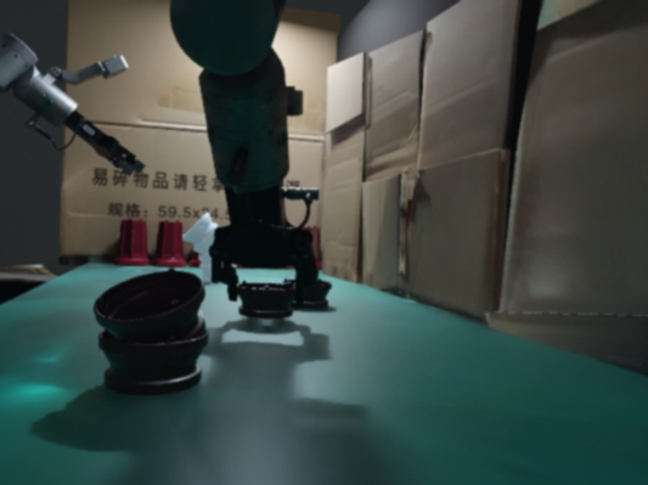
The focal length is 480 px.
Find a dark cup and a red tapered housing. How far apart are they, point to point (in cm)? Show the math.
Dark cup: pixel (254, 295), depth ≈ 44.0 cm
Red tapered housing: pixel (131, 243), depth ≈ 101.9 cm
Difference across the image ≈ 31.9 cm
Depth difference = 101.9 - 44.0 = 57.9 cm
Straight-line distance = sqrt(difference across the image^2 + depth difference^2) = sqrt(31.9^2 + 57.9^2) = 66.1 cm
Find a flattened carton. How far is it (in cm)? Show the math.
Pixel: (412, 151)
Edges: (426, 305), (446, 9)
Apparent span = sqrt((446 - 426)^2 + (305 - 9)^2) = 297 px
Real span ≈ 38.0 cm
Distance from the camera = focal length * real span / apparent span = 480 * 38.0 / 297 = 61.4 cm
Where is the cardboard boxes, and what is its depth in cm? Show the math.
Pixel: (341, 227)
Edges: (342, 279), (346, 59)
Apparent span = sqrt((346 - 342)^2 + (279 - 59)^2) = 220 px
Real span ≈ 41.1 cm
Distance from the camera = focal length * real span / apparent span = 480 * 41.1 / 220 = 89.7 cm
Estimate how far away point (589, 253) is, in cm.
38.9
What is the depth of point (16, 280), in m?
0.97
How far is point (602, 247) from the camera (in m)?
0.38
